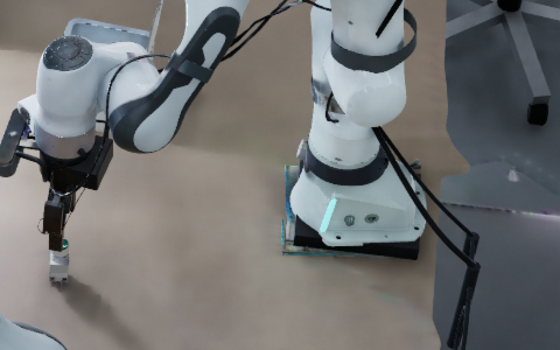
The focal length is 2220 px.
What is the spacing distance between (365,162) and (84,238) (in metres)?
0.467

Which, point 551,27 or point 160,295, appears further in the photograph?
point 551,27

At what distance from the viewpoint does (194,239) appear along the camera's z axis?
141.01 inches

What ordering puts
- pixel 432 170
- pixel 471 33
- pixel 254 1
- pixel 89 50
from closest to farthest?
1. pixel 89 50
2. pixel 432 170
3. pixel 254 1
4. pixel 471 33

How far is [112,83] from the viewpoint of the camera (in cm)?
317.8

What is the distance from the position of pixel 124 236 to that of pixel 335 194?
13.68 inches

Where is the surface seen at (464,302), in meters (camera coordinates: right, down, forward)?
(0.285, 0.197, 3.417)

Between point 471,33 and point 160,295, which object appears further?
point 471,33

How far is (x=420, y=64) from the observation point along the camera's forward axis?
12.877ft

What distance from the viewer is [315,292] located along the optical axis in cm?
353.3

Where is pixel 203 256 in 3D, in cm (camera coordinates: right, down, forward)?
(-12.2, 13.0, 356.0)

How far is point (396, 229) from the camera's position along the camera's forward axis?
3599 millimetres

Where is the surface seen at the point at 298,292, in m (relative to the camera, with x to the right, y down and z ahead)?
(0.029, 0.186, 3.529)

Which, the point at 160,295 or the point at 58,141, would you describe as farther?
the point at 160,295

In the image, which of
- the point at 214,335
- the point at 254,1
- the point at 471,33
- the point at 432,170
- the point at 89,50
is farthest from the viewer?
the point at 471,33

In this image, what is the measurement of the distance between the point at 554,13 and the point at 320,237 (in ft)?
5.423

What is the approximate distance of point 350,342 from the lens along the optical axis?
3.469m

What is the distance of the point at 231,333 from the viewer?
11.339 feet

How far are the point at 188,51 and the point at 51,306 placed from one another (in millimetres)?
560

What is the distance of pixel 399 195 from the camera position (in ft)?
11.699

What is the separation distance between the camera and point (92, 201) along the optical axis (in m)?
3.615

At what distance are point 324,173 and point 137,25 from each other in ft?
1.893

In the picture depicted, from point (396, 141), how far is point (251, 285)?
42.4 centimetres
